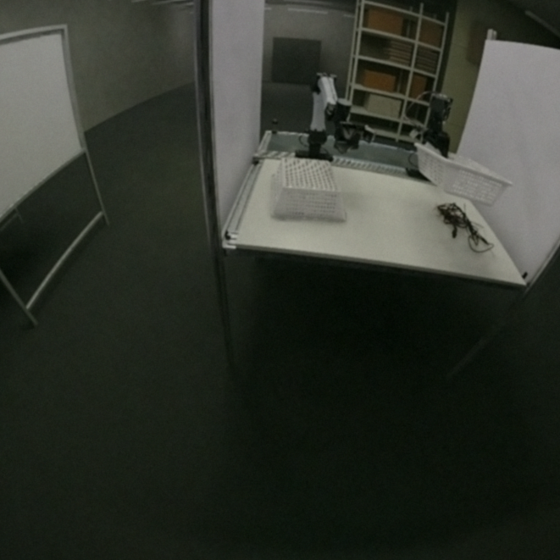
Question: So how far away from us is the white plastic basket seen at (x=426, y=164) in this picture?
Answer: 891 mm.

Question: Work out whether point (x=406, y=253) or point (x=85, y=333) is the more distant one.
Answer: Point (x=85, y=333).

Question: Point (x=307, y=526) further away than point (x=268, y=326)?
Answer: No.

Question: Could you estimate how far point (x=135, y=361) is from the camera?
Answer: 1346 mm.

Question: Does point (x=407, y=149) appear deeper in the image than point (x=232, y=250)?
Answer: Yes.

